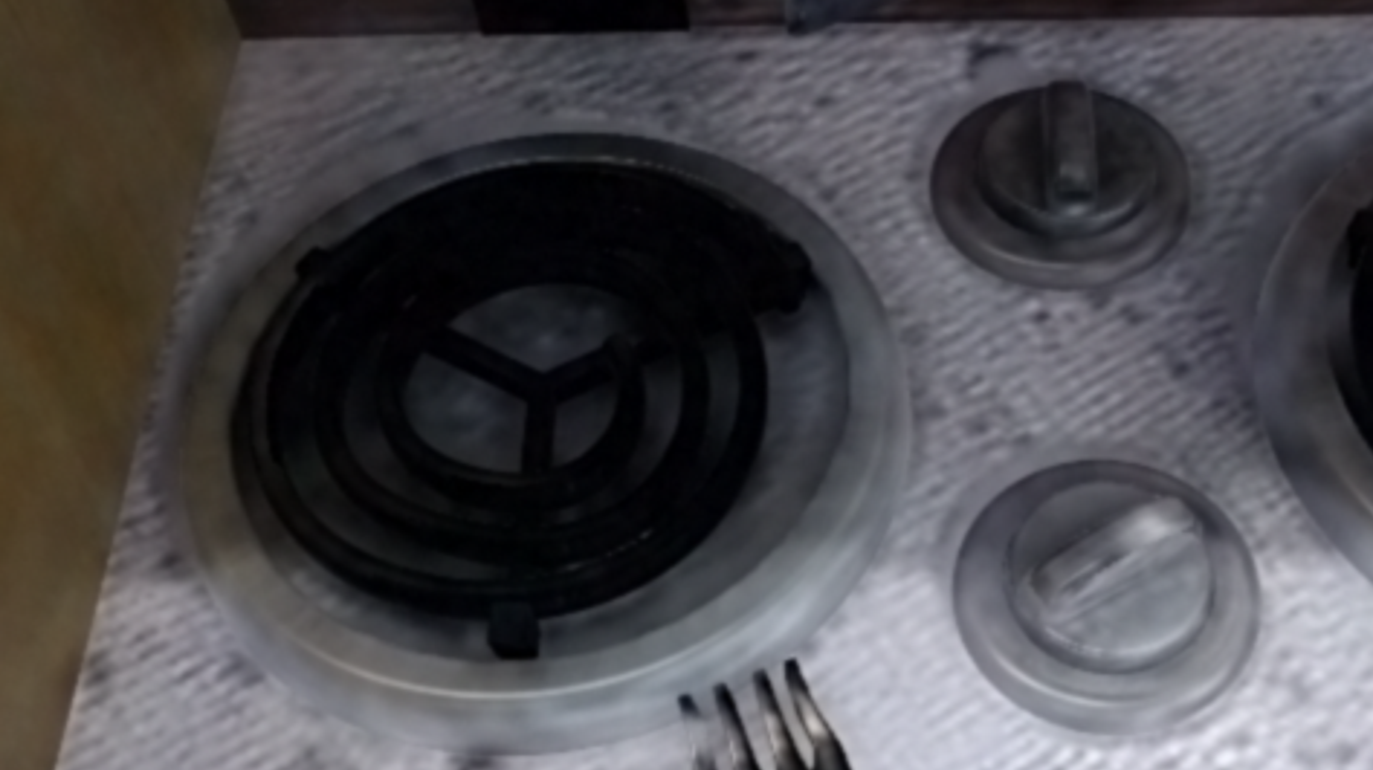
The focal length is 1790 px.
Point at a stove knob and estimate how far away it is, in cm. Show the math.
Pixel: (1096, 154)
Opposite edges: (979, 160), (1155, 160)
Span in pixels = 1155 − 979 = 176 px
True span ≈ 3.5 cm
Distance = focal length × true span / span in pixels = 1790 × 3.5 / 176 = 35.6 cm
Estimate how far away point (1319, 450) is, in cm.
32.1
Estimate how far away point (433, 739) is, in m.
0.299
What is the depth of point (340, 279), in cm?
33.6
